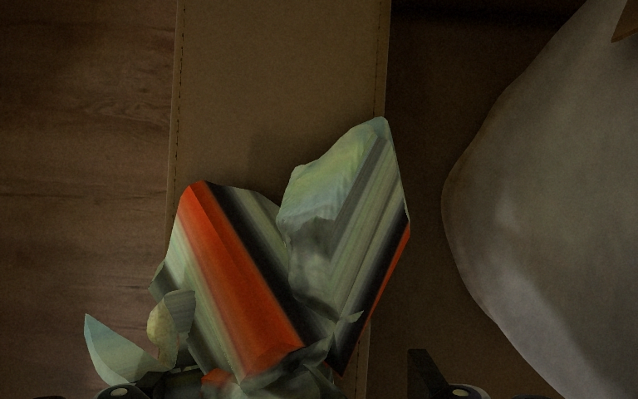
> 2.9 inches forward along the gripper axis — would that still leave it short of the surface at (512, 131)?
A: Yes
B: No
B
> Is the surface at (335, 33) left or right of the robot hand?
A: right
B: left
A
> How far are you from the surface at (228, 61)? Measure from the fingertips.
A: 2.1 inches
B: 8.5 inches
C: 3.4 inches
D: 5.3 inches
D
> Give me the in-plane correction for aiming the gripper at the surface at (512, 131).
A: 4.3 inches left and 4.0 inches up
B: 4.3 inches left and 4.0 inches down
C: 4.3 inches right and 4.0 inches down
D: 4.3 inches right and 4.0 inches up
D
> how far in front of the tool tip is the surface at (335, 33), along the approach
0.7 inches.
> Gripper frame: the surface at (335, 33)'s up/down offset from the tool axis?
A: 5.6 inches down
B: 5.6 inches up
B
